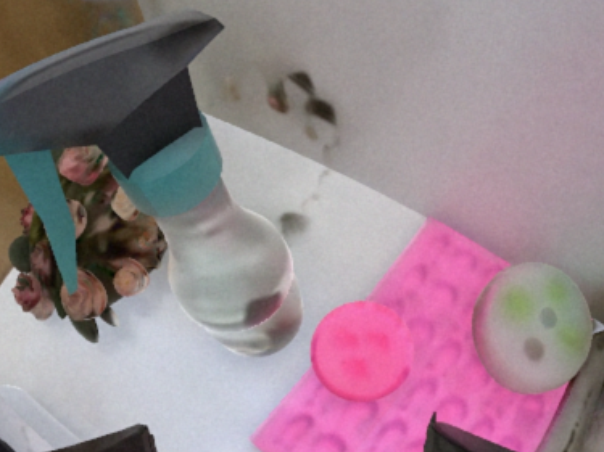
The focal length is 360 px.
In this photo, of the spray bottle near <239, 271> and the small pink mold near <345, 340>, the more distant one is the small pink mold.
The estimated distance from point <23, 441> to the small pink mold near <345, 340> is 18.9 centimeters.
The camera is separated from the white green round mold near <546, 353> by 14.7 centimeters.
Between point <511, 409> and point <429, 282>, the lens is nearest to point <511, 409>.
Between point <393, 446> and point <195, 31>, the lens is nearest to point <195, 31>.
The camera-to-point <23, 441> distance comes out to 12.7 centimeters.
